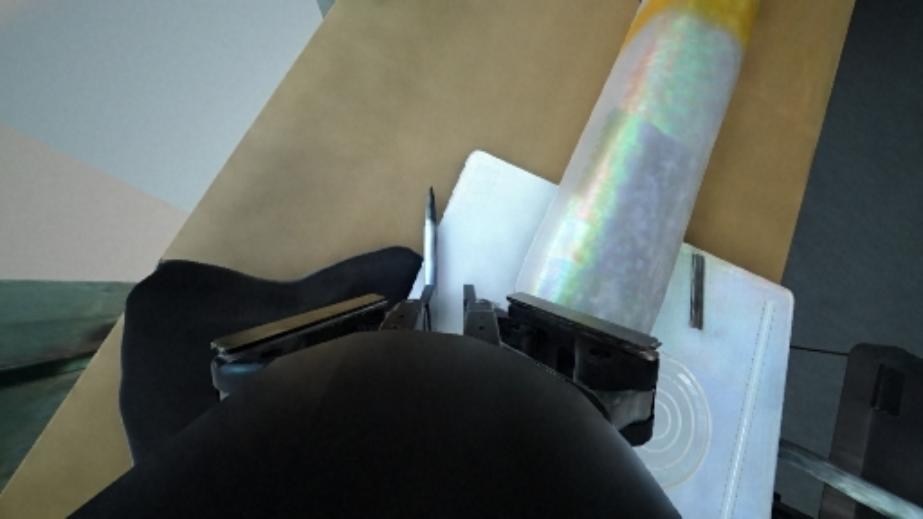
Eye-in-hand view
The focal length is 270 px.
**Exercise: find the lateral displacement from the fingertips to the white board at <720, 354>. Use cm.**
20.8 right

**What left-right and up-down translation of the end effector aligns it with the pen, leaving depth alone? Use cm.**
1.5 left; 2.5 up

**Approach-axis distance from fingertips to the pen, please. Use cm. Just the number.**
1.1

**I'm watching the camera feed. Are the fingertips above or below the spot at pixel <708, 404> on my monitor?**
above

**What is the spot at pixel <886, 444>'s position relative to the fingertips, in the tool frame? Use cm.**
31.9 right; 11.2 down; 0.8 forward

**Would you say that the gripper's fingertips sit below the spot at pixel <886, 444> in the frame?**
no

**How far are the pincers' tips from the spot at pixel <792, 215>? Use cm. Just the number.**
34.8

